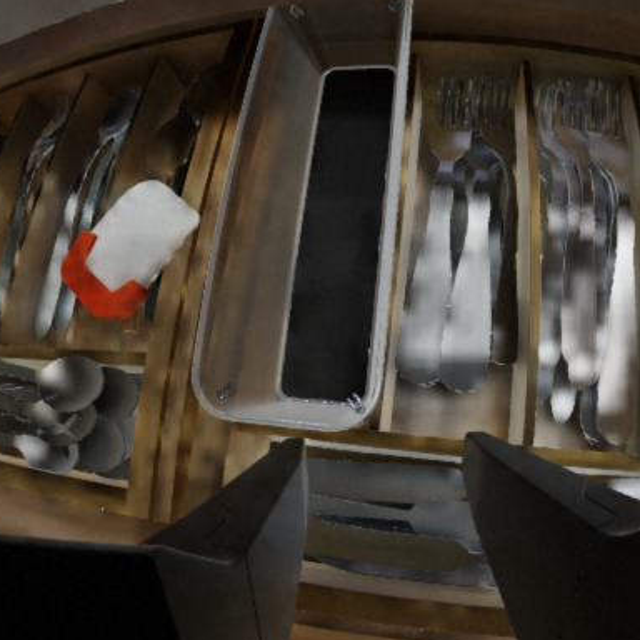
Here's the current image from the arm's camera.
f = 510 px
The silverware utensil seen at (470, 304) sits 9.9 in from the camera.
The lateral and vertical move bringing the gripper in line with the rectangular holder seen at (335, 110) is 0.3 in left and 4.2 in up.
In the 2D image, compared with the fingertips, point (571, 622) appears lower.
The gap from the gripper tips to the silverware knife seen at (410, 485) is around 5.1 in.
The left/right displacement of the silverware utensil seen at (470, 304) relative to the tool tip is 2.3 in right.
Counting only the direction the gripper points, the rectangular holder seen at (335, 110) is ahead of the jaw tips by 8.2 in.
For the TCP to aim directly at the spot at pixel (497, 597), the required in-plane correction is 2.4 in right and 4.2 in down.
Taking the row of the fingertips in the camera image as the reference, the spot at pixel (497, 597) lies below it.
